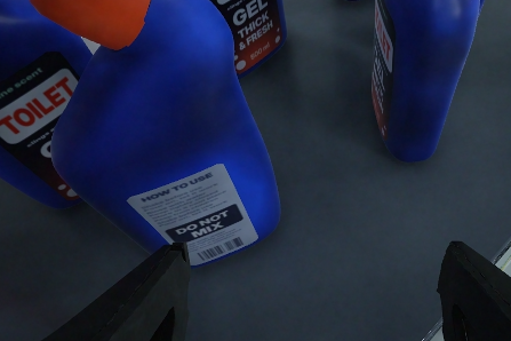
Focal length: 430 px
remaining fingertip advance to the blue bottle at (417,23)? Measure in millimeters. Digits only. 144
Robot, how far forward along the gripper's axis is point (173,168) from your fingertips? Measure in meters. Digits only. 0.084
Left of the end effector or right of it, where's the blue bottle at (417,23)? right
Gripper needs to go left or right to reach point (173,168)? left
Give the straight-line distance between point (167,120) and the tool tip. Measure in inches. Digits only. 3.8
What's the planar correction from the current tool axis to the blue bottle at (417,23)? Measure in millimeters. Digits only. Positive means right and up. [54, 16]
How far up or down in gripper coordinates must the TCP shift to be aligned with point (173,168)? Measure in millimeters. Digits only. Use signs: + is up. -31
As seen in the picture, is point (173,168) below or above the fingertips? above
